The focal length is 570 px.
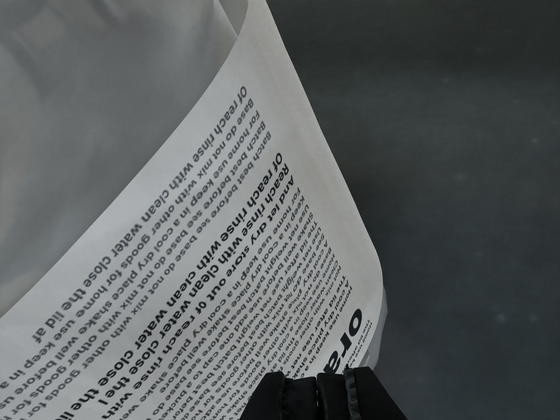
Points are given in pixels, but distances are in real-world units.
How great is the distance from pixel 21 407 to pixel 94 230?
0.107 ft

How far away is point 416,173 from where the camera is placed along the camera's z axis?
30.8cm

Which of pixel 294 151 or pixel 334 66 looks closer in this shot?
pixel 294 151

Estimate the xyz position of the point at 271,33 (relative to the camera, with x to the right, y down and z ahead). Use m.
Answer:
(-0.002, -0.035, 0.115)

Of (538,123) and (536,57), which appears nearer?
(538,123)

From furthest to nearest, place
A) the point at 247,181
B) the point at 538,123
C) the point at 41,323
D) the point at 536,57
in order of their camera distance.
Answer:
the point at 536,57 > the point at 538,123 > the point at 247,181 > the point at 41,323

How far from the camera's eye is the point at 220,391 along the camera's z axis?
130 millimetres

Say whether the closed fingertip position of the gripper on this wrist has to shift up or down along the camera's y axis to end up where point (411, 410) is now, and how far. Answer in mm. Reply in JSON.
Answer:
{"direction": "down", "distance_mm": 51}

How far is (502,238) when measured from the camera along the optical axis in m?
0.272

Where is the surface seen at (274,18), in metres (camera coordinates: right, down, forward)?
(-0.004, -0.143, 0.427)

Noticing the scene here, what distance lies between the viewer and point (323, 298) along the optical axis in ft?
0.493

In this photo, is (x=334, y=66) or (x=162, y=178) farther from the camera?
(x=334, y=66)

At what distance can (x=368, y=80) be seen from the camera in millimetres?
359

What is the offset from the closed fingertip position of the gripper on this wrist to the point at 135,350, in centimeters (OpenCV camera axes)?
(-3.3, -0.9, 0.1)

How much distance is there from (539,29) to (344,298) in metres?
0.254

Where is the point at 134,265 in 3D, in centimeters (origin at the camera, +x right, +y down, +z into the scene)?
(-2.4, 0.9, 9.4)

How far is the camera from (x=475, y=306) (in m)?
0.258

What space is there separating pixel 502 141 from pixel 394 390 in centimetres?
14.3

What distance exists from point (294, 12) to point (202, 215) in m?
0.353

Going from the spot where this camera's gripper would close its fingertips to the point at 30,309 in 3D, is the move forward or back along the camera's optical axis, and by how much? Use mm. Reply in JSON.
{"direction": "back", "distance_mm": 18}

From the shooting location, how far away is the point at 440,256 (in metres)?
0.277

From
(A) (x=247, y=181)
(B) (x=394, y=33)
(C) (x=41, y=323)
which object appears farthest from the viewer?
(B) (x=394, y=33)

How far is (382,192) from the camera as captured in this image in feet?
1.015

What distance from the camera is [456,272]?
0.887 feet

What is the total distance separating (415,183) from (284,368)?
18.3 centimetres

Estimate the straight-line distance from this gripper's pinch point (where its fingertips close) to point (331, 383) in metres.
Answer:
0.009

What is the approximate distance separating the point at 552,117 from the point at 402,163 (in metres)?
0.080
